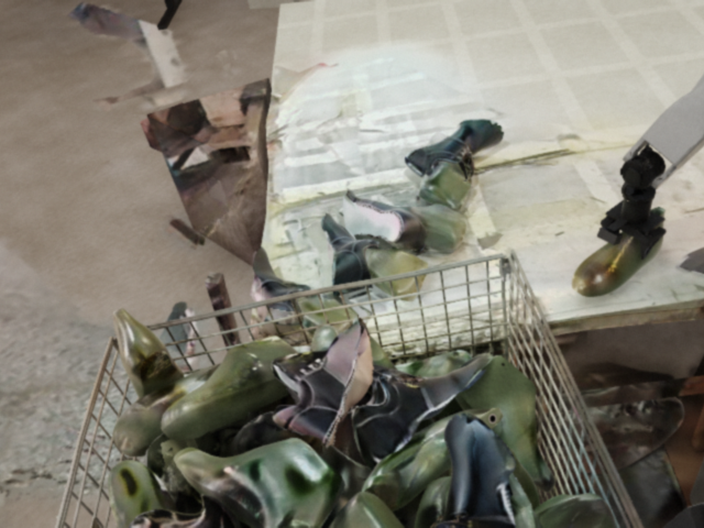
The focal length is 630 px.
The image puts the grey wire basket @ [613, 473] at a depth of 85 cm.
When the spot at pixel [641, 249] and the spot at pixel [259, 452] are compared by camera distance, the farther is the spot at pixel [641, 249].
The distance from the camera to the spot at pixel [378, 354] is 121 cm.
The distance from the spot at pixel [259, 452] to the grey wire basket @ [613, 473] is 52 cm.
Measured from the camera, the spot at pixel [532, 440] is 119 cm away.
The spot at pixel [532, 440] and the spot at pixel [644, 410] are 79 cm apart.
